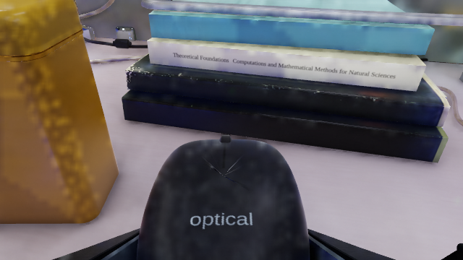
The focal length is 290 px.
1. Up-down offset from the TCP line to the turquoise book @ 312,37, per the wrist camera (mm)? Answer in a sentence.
The turquoise book @ 312,37 is 118 millimetres up.
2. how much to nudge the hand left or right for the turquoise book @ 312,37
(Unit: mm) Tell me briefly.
Close to 74 millimetres right.
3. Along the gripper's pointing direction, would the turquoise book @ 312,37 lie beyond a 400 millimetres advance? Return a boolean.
false
